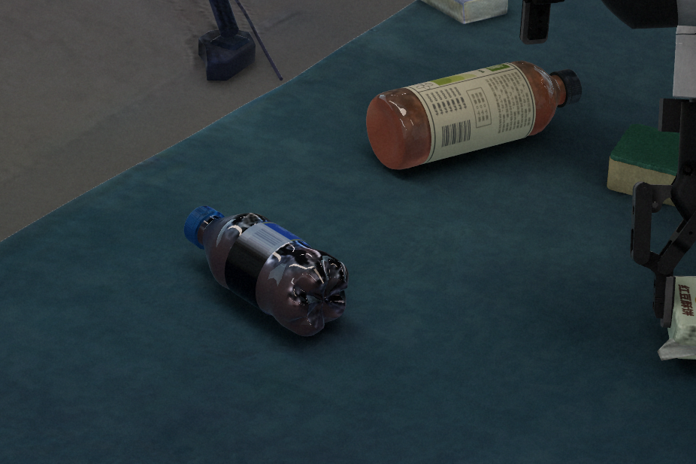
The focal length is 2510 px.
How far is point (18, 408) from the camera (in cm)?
173.4
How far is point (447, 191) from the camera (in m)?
2.033
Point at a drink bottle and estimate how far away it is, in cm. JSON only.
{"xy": [479, 116], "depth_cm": 205.5}
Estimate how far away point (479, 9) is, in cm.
231.9
